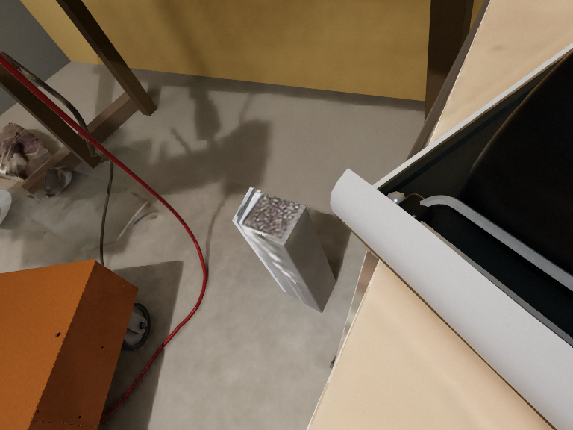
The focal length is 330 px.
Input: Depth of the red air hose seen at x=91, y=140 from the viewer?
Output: The depth is 62.9 centimeters.
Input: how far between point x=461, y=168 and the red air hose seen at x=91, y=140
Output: Close to 69.3 centimeters.
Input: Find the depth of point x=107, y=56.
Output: Somewhere near 146.7 centimeters.
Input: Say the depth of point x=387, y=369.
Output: Point x=387, y=369 sits about 8.7 centimeters away.
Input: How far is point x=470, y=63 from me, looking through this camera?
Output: Roughly 14.8 centimeters.
